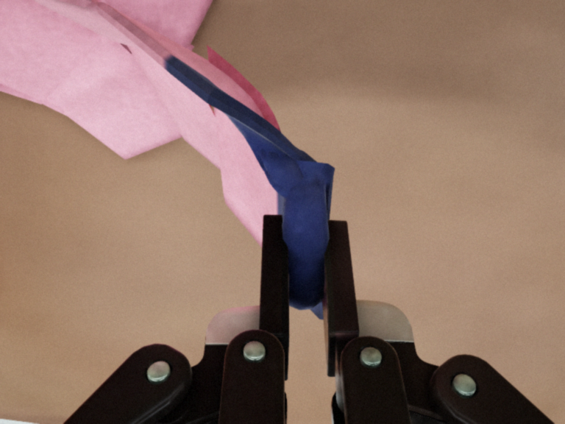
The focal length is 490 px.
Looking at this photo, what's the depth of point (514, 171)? Approx. 0.351 metres.
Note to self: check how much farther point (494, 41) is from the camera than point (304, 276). Approx. 0.160 metres.
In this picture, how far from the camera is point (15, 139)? Approx. 0.332 metres.
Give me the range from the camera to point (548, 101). Approx. 0.312 metres.
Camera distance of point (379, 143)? Approx. 0.334 metres.
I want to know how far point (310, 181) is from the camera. Approx. 0.127 metres.
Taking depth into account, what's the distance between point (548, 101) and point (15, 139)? Approx. 0.354 metres.
